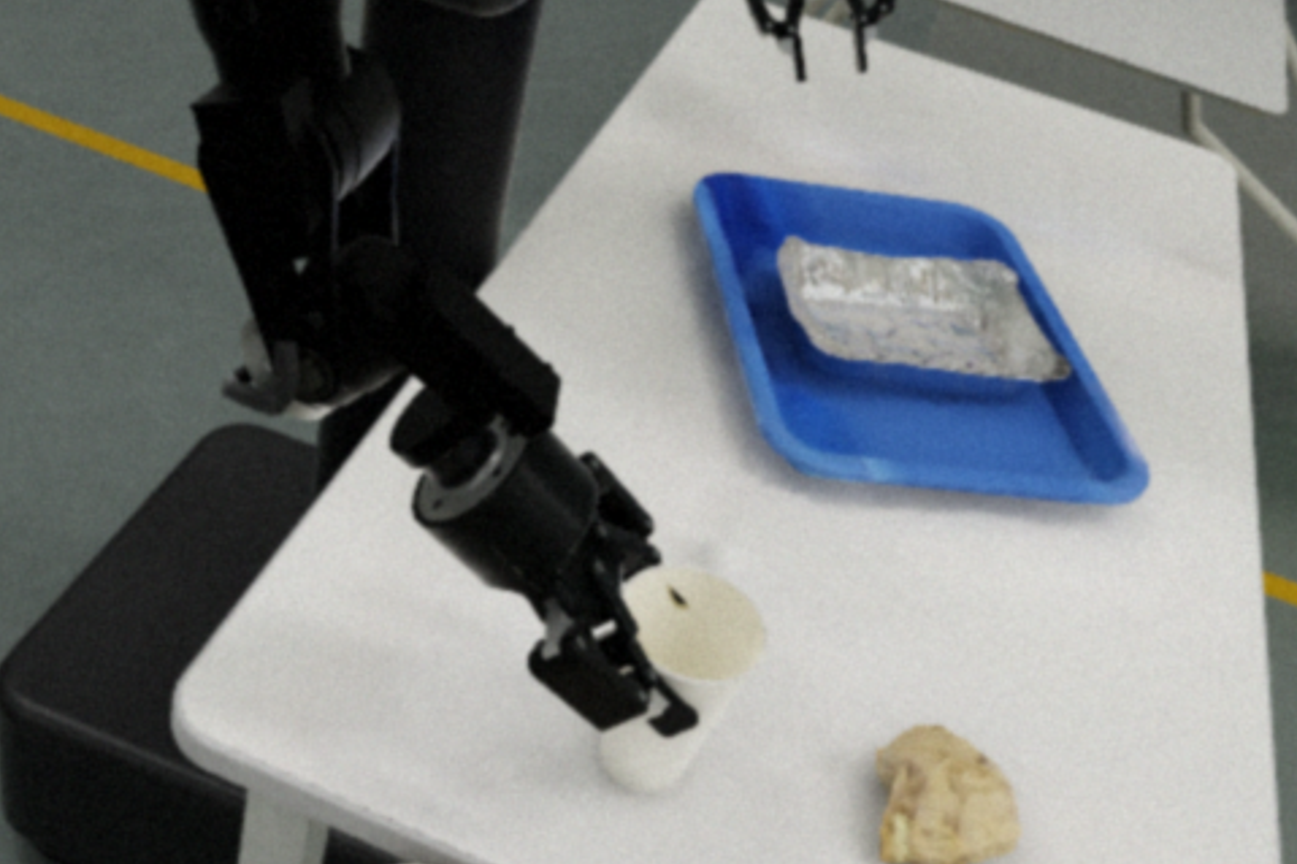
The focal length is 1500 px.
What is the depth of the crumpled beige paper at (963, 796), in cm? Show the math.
Physical size ~ 7.1 cm
Endpoints: (885, 799), (1014, 795)
Apparent size = sqrt((1014 - 885)**2 + (799 - 795)**2) = 129 px
Depth = focal length * physical size / apparent size = 1500 * 7.1 / 129 = 82.6 cm
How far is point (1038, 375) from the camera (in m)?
1.144
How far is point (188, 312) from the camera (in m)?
2.265
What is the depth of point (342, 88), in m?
0.604
